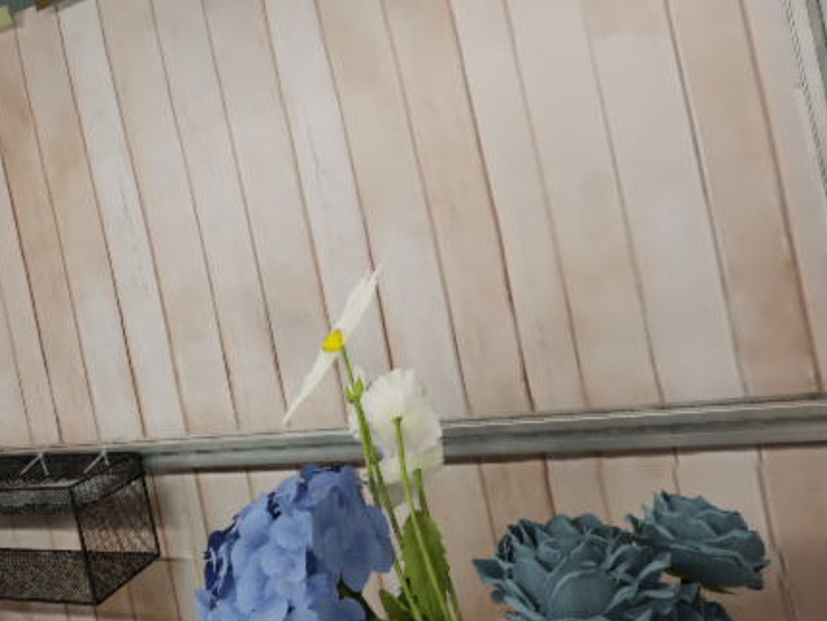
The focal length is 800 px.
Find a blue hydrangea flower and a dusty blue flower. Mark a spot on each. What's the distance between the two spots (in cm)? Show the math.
Blue hydrangea flower: at (277, 546), depth ≈ 44.4 cm
Dusty blue flower: at (566, 591), depth ≈ 41.6 cm
Offset in the image plane ≈ 15.2 cm
Depth offset = 44.4 - 41.6 = 2.8 cm
Total distance = sqrt(offset in the image plane^2 + depth offset^2) = sqrt(15.2^2 + 2.8^2) = 15.5 cm
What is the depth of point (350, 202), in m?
0.85
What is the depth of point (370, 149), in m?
0.83
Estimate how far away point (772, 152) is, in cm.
65.3
